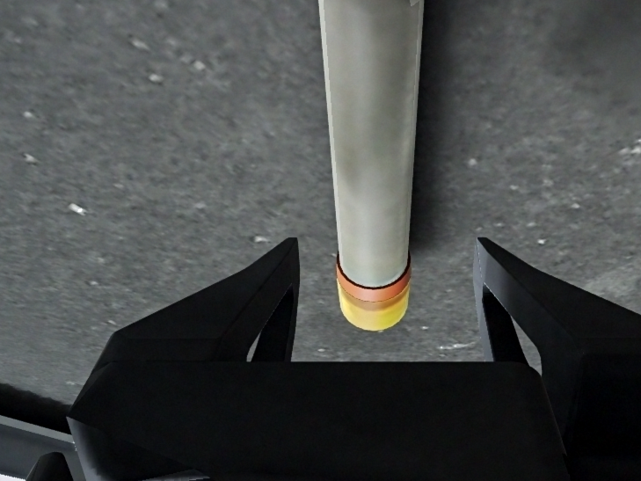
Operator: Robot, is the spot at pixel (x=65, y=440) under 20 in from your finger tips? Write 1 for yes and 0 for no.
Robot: 1
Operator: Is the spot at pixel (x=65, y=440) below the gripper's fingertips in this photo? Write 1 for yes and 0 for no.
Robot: 1.
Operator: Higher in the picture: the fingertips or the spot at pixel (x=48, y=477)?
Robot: The fingertips are higher in the picture.
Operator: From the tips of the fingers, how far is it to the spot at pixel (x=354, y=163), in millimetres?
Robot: 28 mm away.
